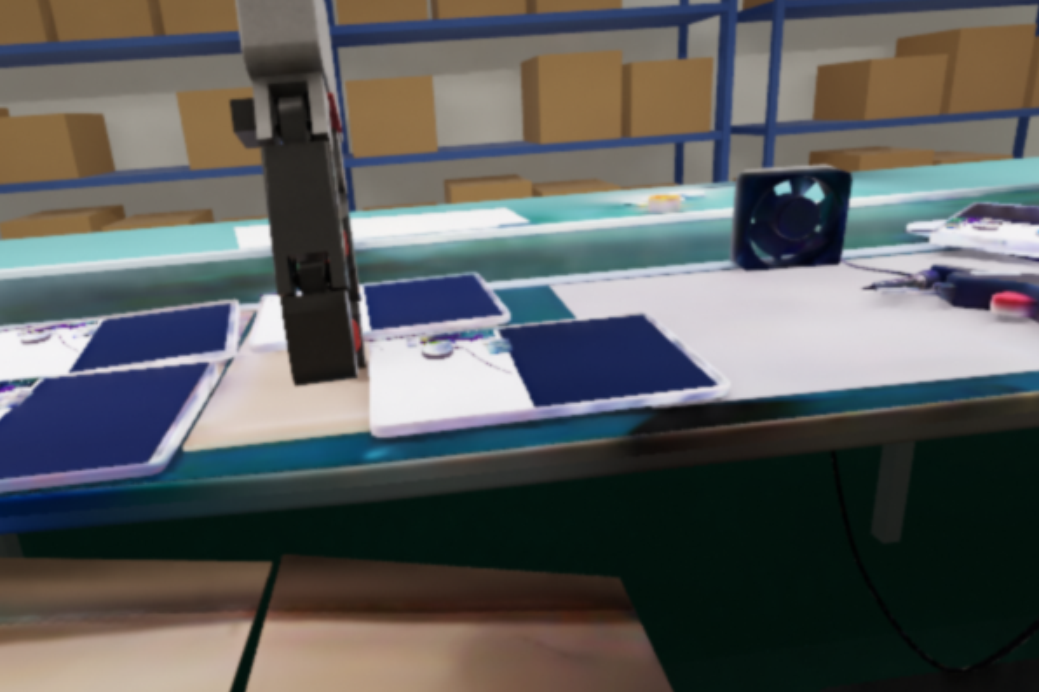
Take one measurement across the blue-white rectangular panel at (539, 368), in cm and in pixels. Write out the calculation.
Physical span ≈ 25.2 cm
Edges: (369, 389), (693, 350)
Span in pixels = √((693 − 369)² + (389 − 350)²) = 326 px
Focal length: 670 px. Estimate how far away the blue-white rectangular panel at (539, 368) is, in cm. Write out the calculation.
Depth = focal length × physical span ÷ span in pixels = 670 × 25.2 ÷ 326 = 51.8 cm
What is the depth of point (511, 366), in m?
0.514
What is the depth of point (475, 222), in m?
1.252
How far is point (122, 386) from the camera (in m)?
0.520
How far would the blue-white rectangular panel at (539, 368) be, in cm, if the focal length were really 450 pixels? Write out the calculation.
Depth = focal length × physical span ÷ span in pixels = 450 × 25.2 ÷ 326 = 34.8 cm
